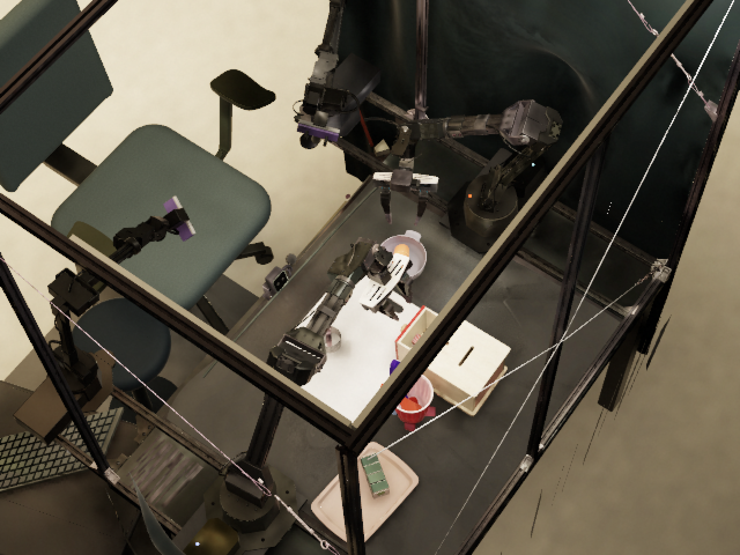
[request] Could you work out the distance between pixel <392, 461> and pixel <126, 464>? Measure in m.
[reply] Looks like 0.60 m.
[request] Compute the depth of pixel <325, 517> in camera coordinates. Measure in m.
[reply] I'd say 3.07 m.
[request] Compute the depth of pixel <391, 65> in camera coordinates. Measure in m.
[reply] 3.53 m or so.
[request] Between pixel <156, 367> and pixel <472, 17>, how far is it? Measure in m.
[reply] Best guess: 1.23 m.
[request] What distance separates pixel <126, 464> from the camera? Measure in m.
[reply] 3.15 m.
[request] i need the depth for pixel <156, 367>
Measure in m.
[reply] Its depth is about 3.60 m.
